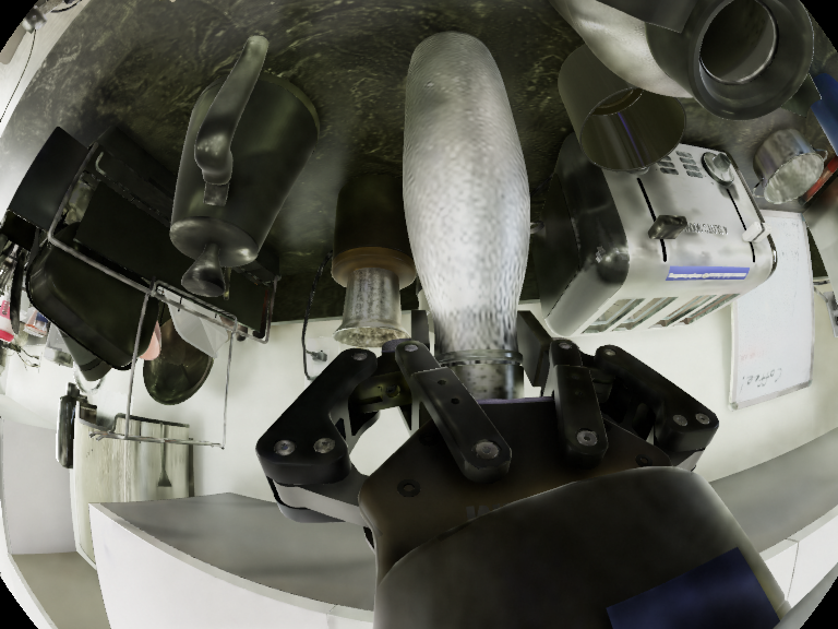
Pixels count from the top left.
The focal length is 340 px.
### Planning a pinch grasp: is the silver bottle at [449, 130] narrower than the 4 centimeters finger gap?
No

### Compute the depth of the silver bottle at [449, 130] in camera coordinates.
15.1 centimeters

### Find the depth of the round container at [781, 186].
28.0 centimeters

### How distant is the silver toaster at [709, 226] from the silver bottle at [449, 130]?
30.6 centimeters

